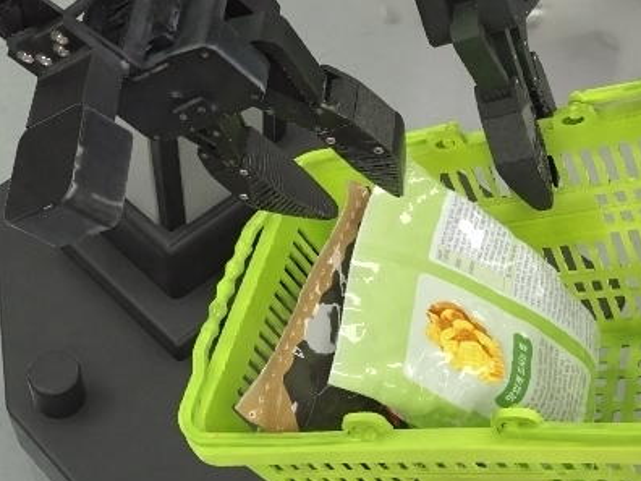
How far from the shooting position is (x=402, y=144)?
58.8 centimetres

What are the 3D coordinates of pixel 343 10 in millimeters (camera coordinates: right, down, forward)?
(37, -395, 1944)

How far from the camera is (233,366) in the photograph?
0.72 m

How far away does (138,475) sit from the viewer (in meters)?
1.04

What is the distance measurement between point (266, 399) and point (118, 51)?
25.8 cm

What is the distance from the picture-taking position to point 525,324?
0.69m

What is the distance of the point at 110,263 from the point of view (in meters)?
1.17

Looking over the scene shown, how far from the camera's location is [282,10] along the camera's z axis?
1.94m

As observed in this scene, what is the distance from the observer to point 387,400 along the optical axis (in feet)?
2.06

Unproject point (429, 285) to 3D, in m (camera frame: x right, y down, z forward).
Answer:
(0.064, 0.027, 0.675)

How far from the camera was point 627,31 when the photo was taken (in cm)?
191.5

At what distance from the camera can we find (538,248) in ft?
2.61

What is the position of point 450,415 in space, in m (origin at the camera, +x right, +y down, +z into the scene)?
(0.073, 0.100, 0.644)
